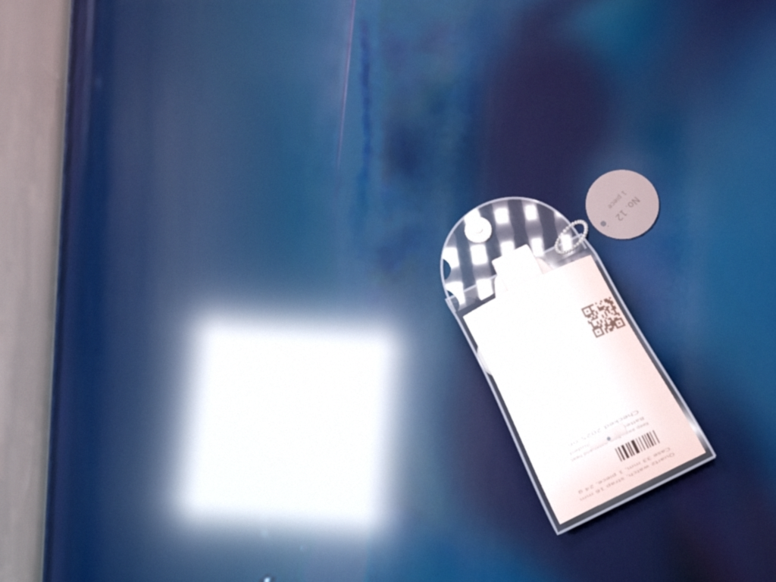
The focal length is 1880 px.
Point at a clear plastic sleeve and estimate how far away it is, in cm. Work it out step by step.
Location: (563, 329)
Endpoints: (489, 201), (637, 496)
Size in pixels = sqrt((637 - 489)^2 + (496 - 201)^2) = 330 px
True size: about 13.8 cm
Distance from the camera = focal length * true size / size in pixels = 1880 * 13.8 / 330 = 78.6 cm
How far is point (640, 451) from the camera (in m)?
0.740
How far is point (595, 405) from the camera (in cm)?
74.4
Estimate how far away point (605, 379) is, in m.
0.746
